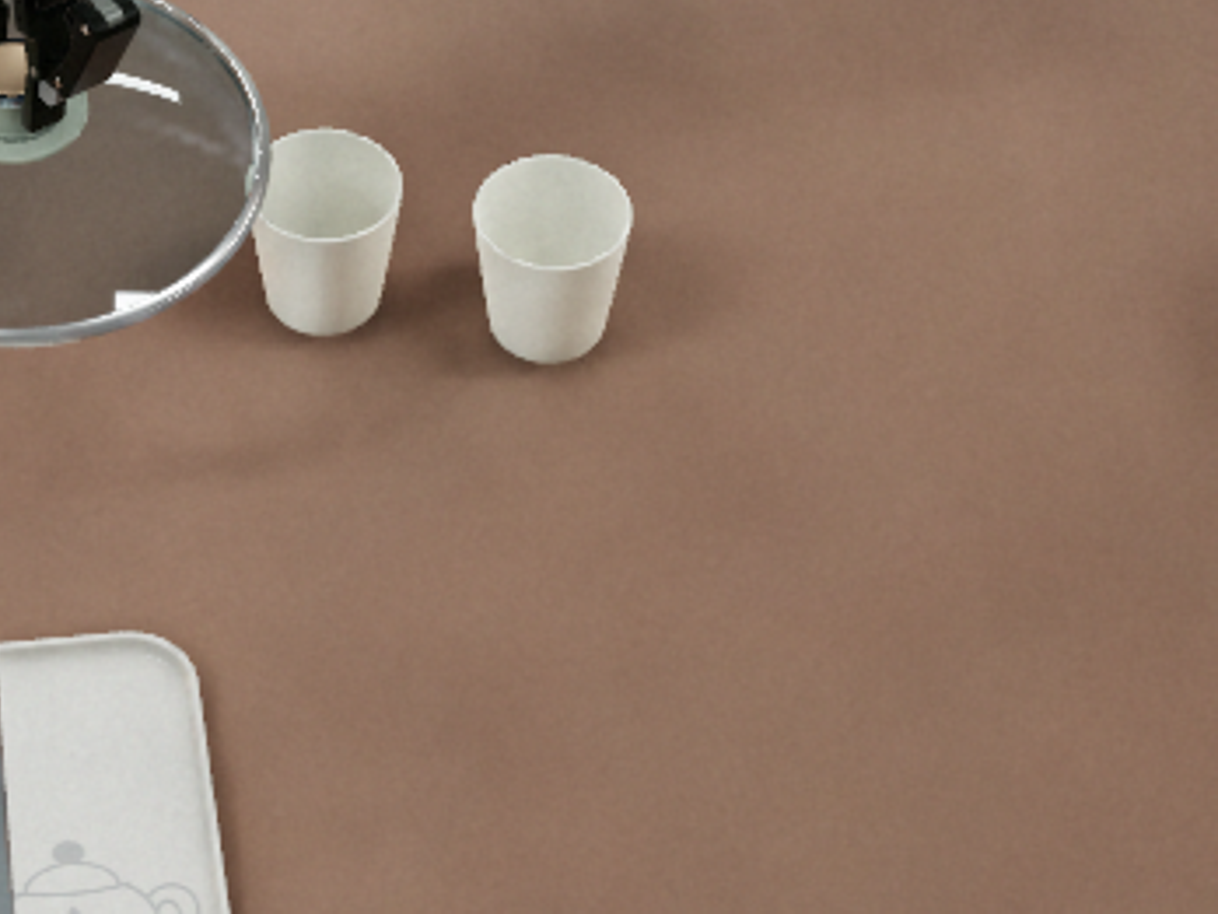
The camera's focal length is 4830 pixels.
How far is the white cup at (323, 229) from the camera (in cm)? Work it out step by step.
Actual size ~ 10.4 cm
Edges: (301, 332), (346, 130)
Size in pixels = sqrt((346 - 301)**2 + (332 - 130)**2) = 207 px
Depth = focal length * actual size / size in pixels = 4830 * 10.4 / 207 = 242.7 cm
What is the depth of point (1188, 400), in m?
2.370
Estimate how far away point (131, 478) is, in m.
2.356
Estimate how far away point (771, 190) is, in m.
2.480
